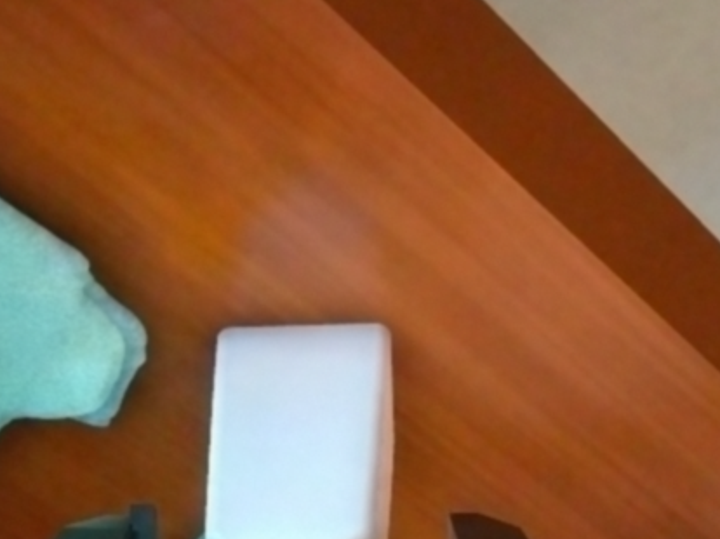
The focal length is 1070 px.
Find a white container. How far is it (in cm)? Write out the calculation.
Position in the image: (291, 383)
Opposite edges: (209, 471), (390, 482)
Size in pixels = √((390 - 209)² + (482 - 471)²) = 181 px
True size ≈ 3.5 cm
Distance = focal length × true size / size in pixels = 1070 × 3.5 / 181 = 20.7 cm
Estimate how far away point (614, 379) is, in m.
0.228
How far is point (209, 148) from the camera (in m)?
0.197
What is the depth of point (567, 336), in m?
0.221
